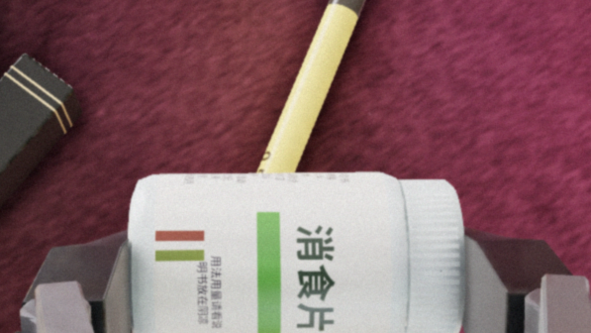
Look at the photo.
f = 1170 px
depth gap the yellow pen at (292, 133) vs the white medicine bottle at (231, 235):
0.10 m.
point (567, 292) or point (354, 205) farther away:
Point (354, 205).
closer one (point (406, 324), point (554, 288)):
Point (554, 288).
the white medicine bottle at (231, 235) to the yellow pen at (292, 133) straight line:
0.10 m.
